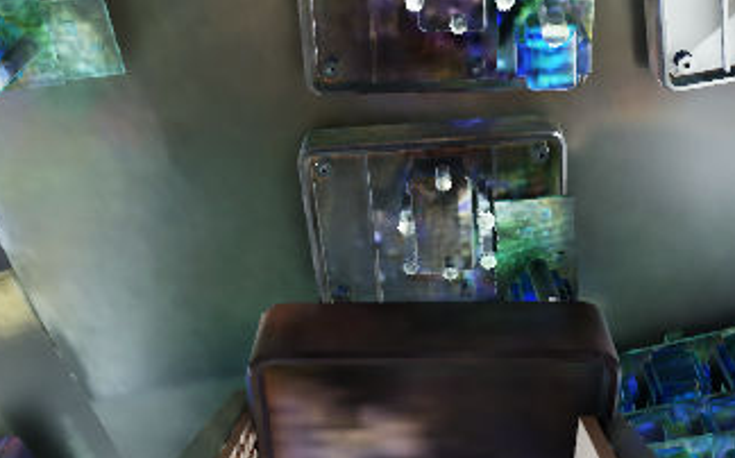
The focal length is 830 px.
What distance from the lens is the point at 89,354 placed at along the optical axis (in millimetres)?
363

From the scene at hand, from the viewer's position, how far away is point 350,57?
277 mm

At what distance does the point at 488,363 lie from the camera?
0.521ft

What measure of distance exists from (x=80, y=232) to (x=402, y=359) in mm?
212

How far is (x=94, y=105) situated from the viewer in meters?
0.305

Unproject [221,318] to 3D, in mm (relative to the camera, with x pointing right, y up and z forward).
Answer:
(-60, -37, 350)

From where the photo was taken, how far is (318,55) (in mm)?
278

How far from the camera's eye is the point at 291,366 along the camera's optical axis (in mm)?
165

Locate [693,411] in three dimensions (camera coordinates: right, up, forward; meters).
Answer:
(0.123, -0.069, 0.308)

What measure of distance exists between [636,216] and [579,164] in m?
0.033

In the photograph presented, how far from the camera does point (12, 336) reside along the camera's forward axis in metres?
0.389

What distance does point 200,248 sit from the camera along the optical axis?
0.333 metres

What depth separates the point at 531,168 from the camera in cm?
29.4

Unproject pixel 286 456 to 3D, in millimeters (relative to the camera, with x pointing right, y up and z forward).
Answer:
(-17, -48, 177)

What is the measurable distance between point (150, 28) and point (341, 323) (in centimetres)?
16.5
